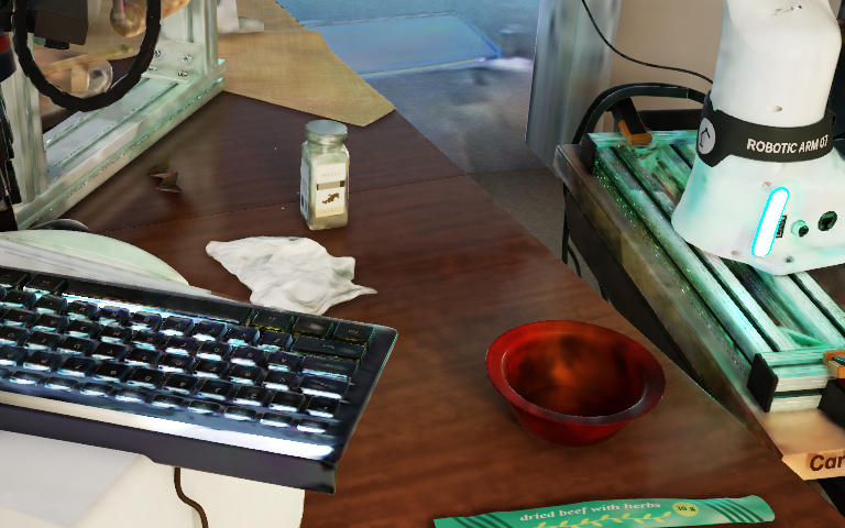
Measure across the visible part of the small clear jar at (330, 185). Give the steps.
Real span ≈ 5.2 cm
Endpoints: (300, 185), (348, 185)
Span in the image = 348 - 300 = 48 px
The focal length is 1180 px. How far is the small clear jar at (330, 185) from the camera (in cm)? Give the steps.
Distance from the camera = focal length × real span / span in the image = 1180 × 5.2 / 48 = 127.8 cm
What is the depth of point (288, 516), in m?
0.761
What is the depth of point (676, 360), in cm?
118.5
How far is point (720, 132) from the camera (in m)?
1.138
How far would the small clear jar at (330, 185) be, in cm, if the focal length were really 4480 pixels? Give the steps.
Distance from the camera = focal length × real span / span in the image = 4480 × 5.2 / 48 = 485.3 cm
